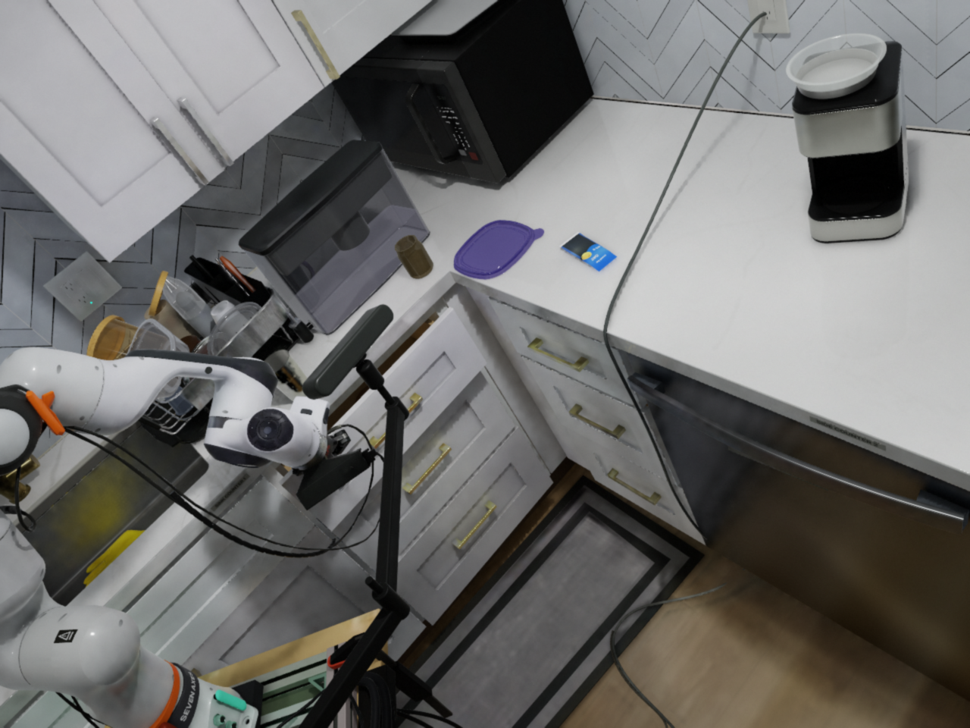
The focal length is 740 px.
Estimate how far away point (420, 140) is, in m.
1.829
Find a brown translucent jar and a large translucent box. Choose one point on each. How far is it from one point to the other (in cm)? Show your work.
Brown translucent jar: pixel (412, 262), depth: about 161.2 cm
Large translucent box: pixel (336, 248), depth: about 157.5 cm
Difference across the image: about 16.0 cm
Depth difference = 161.2 - 157.5 = 3.7 cm
Distance = sqrt(difference across the image^2 + depth difference^2) = sqrt(16.0^2 + 3.7^2) = 16.4 cm
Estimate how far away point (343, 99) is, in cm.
195.5
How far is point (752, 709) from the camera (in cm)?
167.4
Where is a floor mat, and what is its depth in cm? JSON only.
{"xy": [534, 678], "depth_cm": 192.0}
